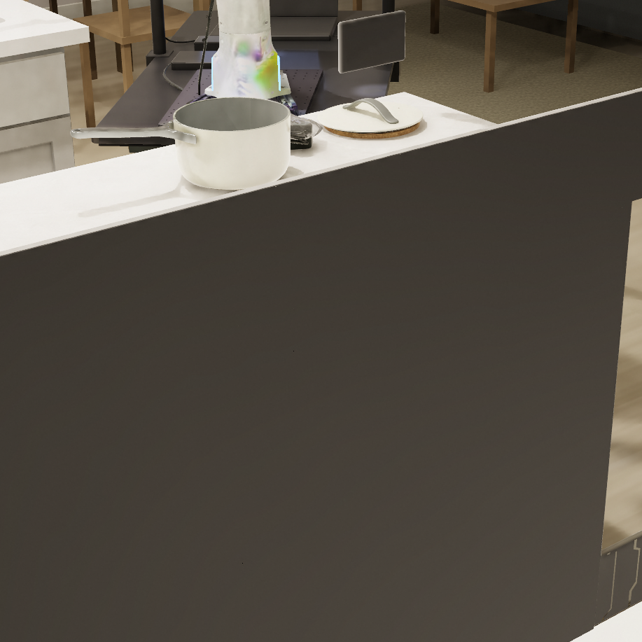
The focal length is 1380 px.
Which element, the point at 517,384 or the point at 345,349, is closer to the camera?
the point at 345,349

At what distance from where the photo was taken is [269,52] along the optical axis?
2935 millimetres

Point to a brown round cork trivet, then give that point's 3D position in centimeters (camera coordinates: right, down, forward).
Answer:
[413, 127], at (17.4, -36.3, 259.8)

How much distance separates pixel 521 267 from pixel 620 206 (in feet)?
0.77

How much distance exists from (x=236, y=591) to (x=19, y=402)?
1.758 feet

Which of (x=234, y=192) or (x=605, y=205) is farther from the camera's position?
(x=605, y=205)

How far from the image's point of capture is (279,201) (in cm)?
191.2

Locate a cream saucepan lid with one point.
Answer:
(367,110)

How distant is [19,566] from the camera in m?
1.86

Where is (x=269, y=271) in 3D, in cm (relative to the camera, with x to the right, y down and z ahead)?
(-7.2, -6.9, 194.5)

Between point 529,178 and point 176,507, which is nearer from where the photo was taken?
point 176,507

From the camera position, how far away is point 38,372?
5.825 feet

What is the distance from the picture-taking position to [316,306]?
6.627 ft

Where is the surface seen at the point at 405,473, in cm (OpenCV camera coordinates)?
(13.7, 25.0, 226.2)

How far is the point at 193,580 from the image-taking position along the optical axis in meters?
2.06

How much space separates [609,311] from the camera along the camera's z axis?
2435mm

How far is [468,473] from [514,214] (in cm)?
46.0

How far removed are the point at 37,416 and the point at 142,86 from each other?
157.2cm

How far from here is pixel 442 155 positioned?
2065mm
